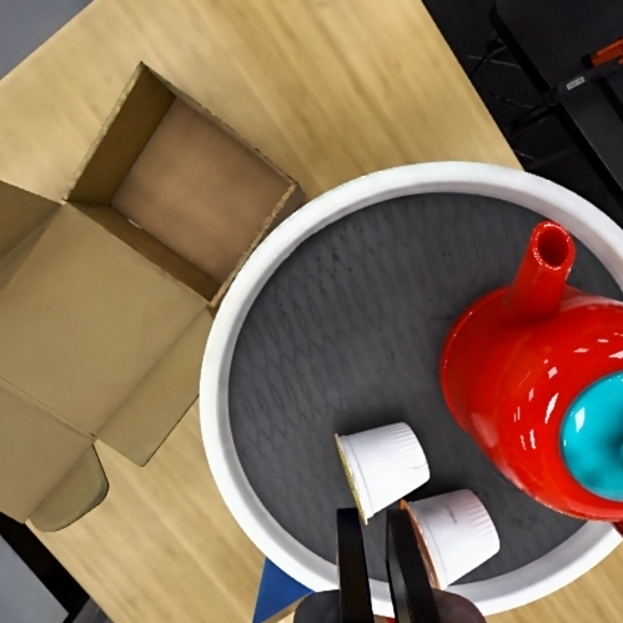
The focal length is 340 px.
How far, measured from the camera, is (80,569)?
487 mm

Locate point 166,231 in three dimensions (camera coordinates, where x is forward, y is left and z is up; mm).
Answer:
(385, 161, 93)

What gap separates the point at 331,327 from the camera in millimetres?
217

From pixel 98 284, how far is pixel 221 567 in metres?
0.40

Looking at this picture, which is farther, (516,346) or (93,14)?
(93,14)

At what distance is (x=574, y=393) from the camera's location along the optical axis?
132 mm

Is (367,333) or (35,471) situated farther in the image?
(35,471)

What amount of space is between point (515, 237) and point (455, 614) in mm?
186

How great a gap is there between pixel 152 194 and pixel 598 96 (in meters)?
0.56

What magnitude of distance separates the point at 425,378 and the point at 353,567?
14.5cm

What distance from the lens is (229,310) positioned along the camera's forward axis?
0.20 m

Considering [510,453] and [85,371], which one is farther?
[85,371]

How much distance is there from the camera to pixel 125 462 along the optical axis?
451mm

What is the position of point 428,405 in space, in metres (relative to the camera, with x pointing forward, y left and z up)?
(0.225, -0.079, -0.061)

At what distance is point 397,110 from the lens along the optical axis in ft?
1.13

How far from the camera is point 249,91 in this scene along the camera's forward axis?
35.1 centimetres

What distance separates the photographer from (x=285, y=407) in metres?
0.23
